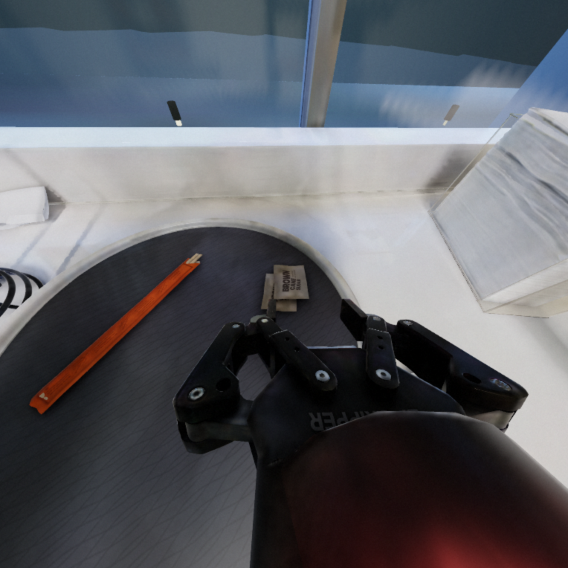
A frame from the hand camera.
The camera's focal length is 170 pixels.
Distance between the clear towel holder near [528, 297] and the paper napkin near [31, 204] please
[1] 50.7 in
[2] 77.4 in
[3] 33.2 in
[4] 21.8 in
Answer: 3
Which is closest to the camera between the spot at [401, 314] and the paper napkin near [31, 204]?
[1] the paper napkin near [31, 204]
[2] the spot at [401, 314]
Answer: 2
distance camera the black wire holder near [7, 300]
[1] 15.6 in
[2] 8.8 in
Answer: 2
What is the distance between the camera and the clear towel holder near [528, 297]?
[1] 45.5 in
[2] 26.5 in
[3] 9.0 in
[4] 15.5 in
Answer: 3
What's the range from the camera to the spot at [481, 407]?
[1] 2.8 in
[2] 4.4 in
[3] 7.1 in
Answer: 1
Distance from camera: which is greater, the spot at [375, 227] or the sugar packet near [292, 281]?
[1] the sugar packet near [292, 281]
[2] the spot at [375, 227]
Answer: 2
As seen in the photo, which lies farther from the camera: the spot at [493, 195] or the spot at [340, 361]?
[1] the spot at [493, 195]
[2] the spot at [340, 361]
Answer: 1
